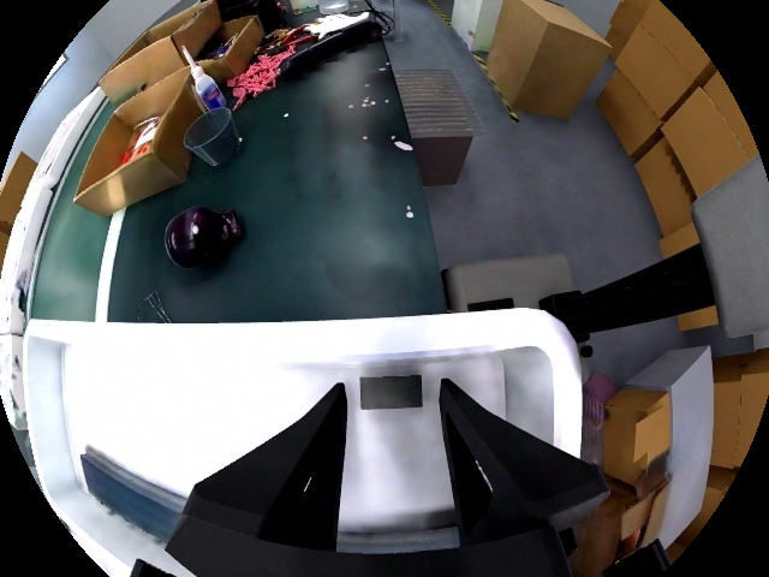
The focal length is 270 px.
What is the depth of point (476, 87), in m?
1.29
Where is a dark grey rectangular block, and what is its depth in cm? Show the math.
Position in the image: (386, 392)
Edges: (360, 393), (421, 390)
Apparent span = √((421 − 360)² + (393 − 390)²) = 61 px
Real span ≈ 2.8 cm
Depth = focal length × real span / apparent span = 270 × 2.8 / 61 = 12.4 cm
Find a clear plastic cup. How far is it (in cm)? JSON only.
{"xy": [214, 141], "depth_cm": 22.3}
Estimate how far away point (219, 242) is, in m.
0.21
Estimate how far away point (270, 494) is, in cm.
3.9
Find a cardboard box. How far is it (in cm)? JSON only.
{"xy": [115, 178], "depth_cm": 20.0}
